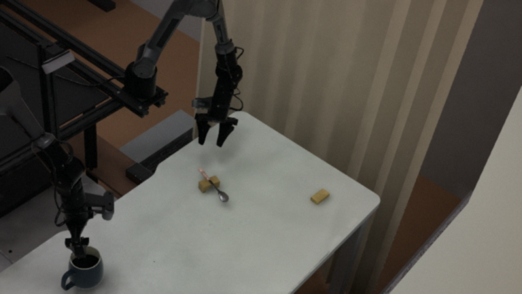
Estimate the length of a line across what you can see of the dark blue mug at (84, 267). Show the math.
Physical size ~ 9.0 cm
Edge pixels: (67, 268), (103, 266)
Size in the image = sqrt((103 - 67)**2 + (268 - 266)**2) = 36 px
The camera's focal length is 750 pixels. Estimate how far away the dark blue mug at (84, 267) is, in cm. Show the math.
Depth = focal length * physical size / size in the image = 750 * 9.0 / 36 = 187.5 cm
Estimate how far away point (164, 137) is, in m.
3.094
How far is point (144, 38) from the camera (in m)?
4.052
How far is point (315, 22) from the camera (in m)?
2.367
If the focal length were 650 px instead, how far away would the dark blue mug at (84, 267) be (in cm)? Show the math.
Depth = focal length * physical size / size in the image = 650 * 9.0 / 36 = 162.5 cm
